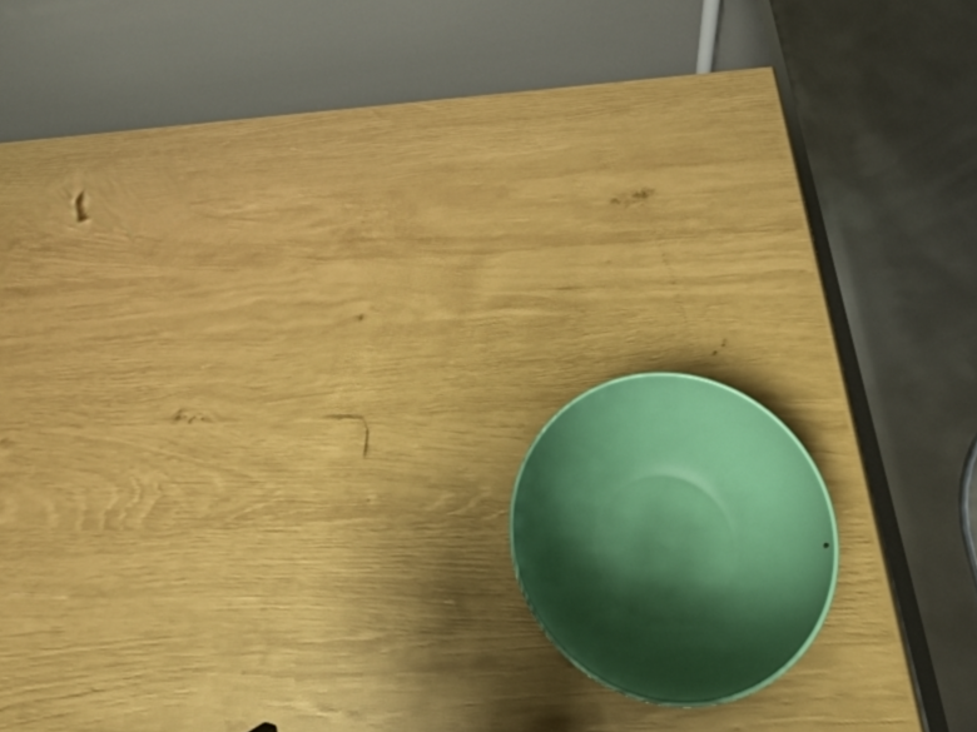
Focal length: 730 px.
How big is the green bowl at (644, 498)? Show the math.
Actual size ≈ 14.8 cm
Edge pixels: (561, 652), (787, 426)
Apparent size = √((787 − 561)² + (652 − 426)²) = 320 px
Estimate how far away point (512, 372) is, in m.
0.455
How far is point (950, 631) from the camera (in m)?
0.362
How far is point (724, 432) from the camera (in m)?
0.383
